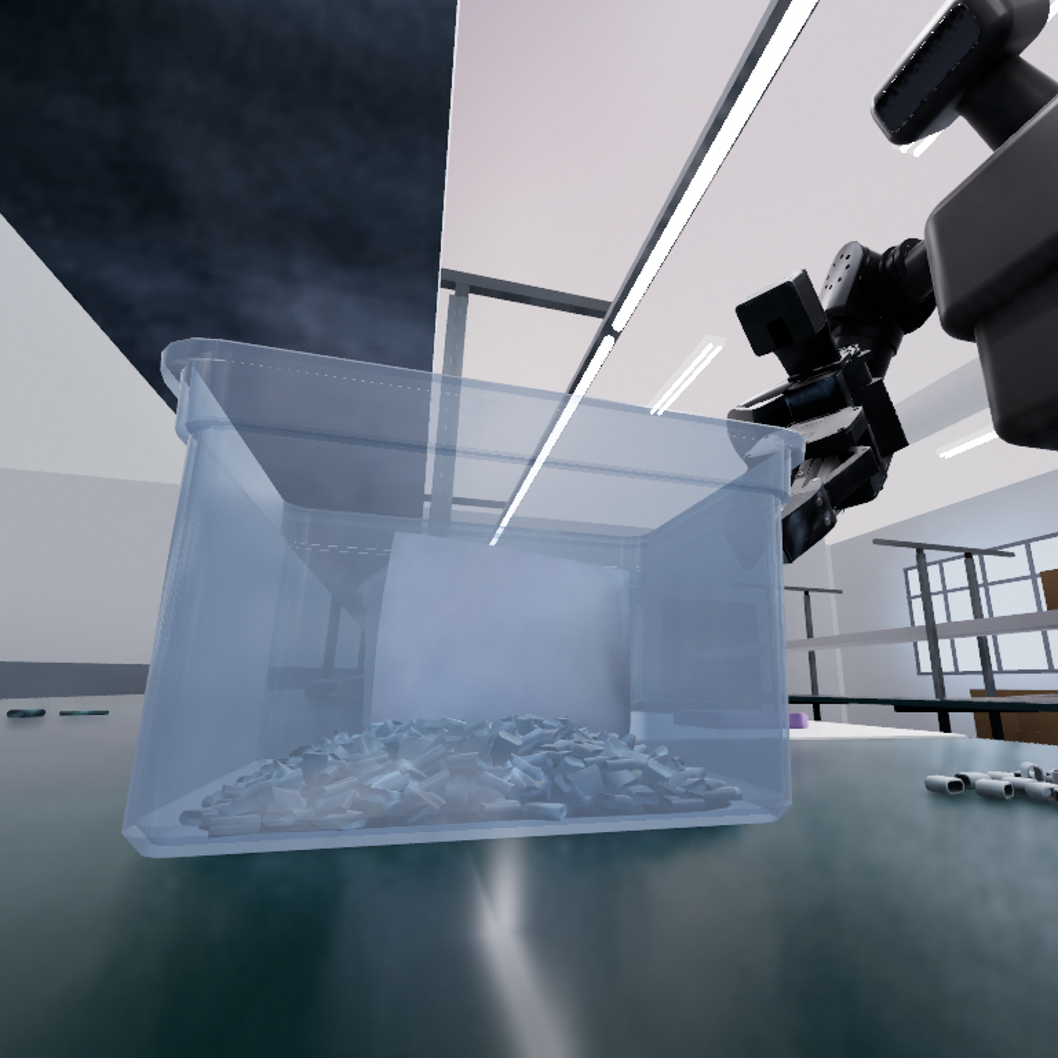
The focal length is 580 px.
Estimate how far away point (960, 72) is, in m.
0.593
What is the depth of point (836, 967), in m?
0.086
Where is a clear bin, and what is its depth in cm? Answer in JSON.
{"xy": [309, 608], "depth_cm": 14.8}
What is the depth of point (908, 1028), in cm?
7.0
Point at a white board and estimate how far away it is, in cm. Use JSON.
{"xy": [893, 736], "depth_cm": 50.0}
